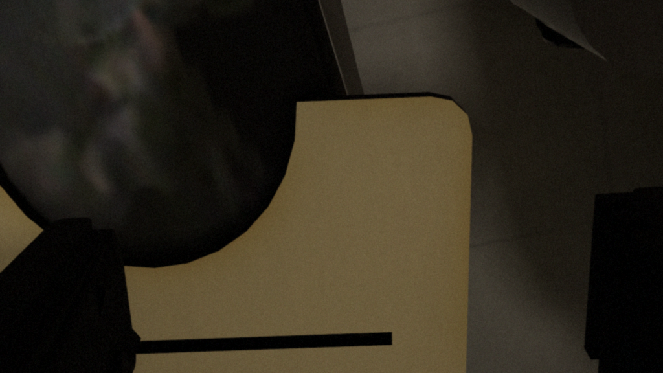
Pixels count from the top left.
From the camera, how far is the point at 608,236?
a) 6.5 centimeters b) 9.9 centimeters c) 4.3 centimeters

a)

